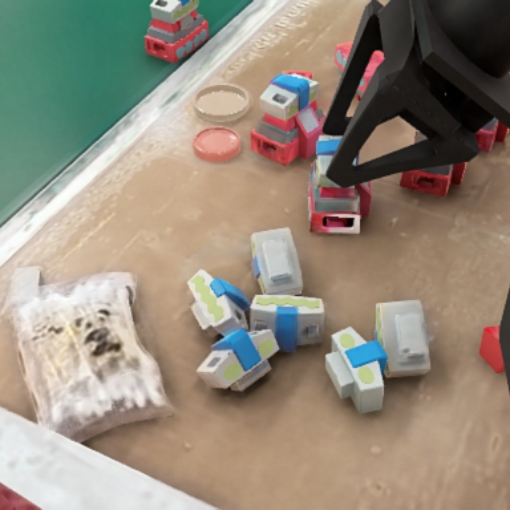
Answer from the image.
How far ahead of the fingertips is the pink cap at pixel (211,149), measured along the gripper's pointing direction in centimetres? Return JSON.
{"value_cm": 38}
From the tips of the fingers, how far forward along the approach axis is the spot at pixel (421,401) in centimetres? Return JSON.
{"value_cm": 18}
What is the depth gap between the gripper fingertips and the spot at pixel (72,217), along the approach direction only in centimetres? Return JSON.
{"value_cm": 32}
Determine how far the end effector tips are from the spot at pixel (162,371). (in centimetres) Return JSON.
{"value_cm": 29}
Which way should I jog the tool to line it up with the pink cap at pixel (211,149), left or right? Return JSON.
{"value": "left"}
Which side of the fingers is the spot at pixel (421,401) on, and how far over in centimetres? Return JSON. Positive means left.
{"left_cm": -8}
